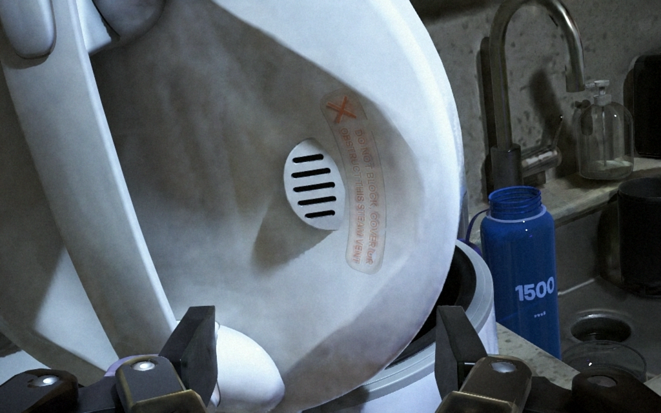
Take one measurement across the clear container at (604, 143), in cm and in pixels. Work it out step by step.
True size ≈ 17.2 cm
Edge pixels: (603, 80), (606, 179)
Size in pixels = √((606 - 603)² + (179 - 80)²) = 99 px
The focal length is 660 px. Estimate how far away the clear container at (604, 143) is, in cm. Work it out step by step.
Depth = focal length · true size / size in pixels = 660 · 17.2 / 99 = 114.7 cm
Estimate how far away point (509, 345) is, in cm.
74.3
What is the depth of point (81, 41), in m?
0.218
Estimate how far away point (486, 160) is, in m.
1.141
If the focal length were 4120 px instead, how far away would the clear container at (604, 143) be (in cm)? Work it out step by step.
Depth = focal length · true size / size in pixels = 4120 · 17.2 / 99 = 715.8 cm
